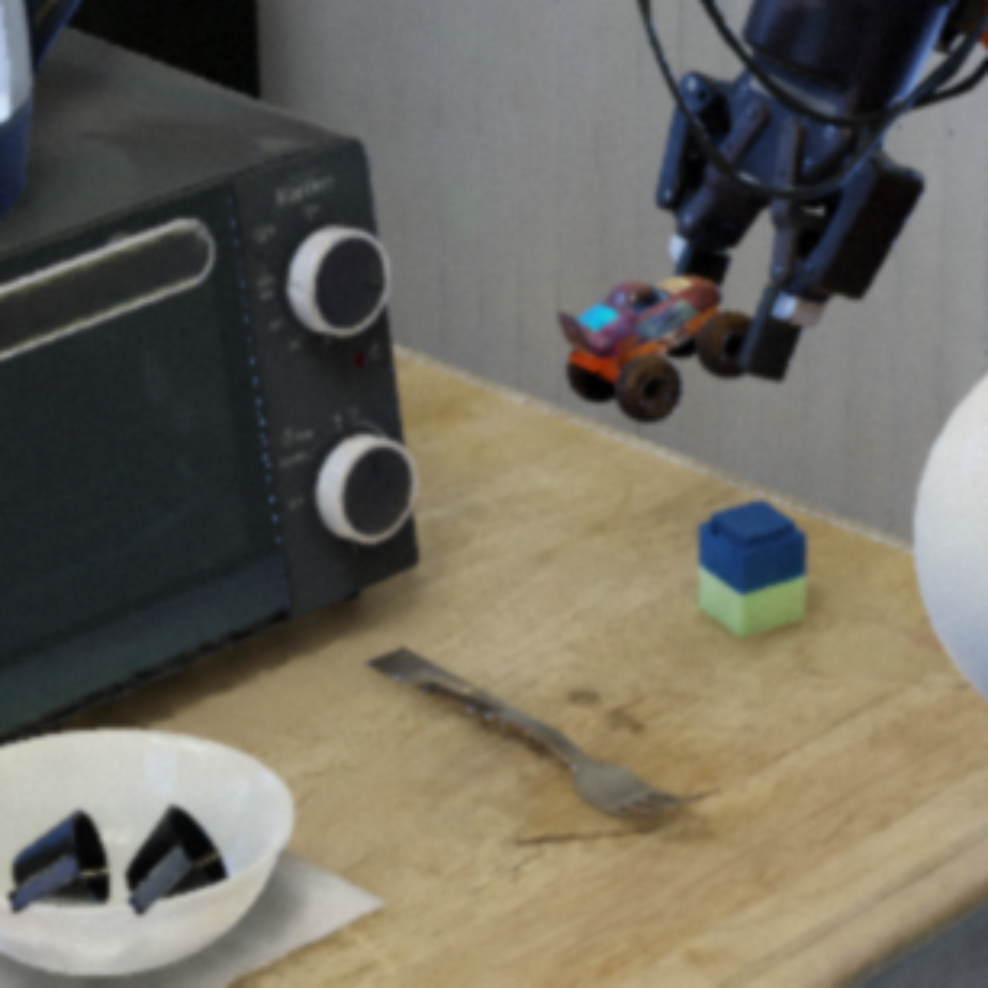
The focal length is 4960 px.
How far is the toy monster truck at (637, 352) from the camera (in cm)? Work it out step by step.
Real size: about 7.4 cm
Edge pixels: (570, 385), (730, 309)
Apparent size = sqrt((730 - 570)^2 + (385 - 309)^2) = 177 px
Depth = focal length * real size / apparent size = 4960 * 7.4 / 177 = 207.4 cm
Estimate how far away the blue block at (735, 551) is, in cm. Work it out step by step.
Real size: about 4.6 cm
Edge pixels: (698, 563), (804, 531)
Apparent size = sqrt((804 - 698)^2 + (563 - 531)^2) = 111 px
Depth = focal length * real size / apparent size = 4960 * 4.6 / 111 = 205.5 cm
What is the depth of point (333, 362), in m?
1.977
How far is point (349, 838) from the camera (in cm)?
187.1
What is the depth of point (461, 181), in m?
3.720
